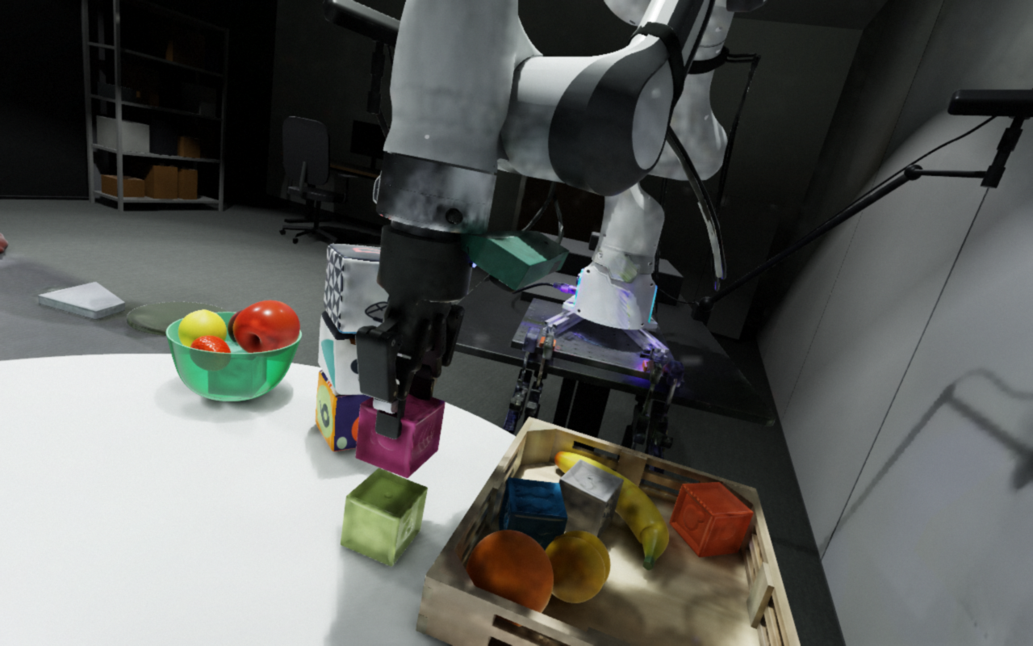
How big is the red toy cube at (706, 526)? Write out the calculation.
Physical size ~ 8.3 cm
Endpoints: (695, 553), (723, 485)
Size in the image = sqrt((723 - 695)**2 + (553 - 485)**2) = 74 px
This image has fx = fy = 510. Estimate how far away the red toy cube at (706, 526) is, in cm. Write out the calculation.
Distance = focal length * physical size / size in the image = 510 * 8.3 / 74 = 57.2 cm
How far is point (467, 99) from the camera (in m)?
0.351
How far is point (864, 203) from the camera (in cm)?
111.1
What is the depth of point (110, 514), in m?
0.449
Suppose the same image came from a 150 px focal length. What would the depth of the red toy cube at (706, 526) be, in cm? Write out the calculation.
Distance = focal length * physical size / size in the image = 150 * 8.3 / 74 = 16.8 cm
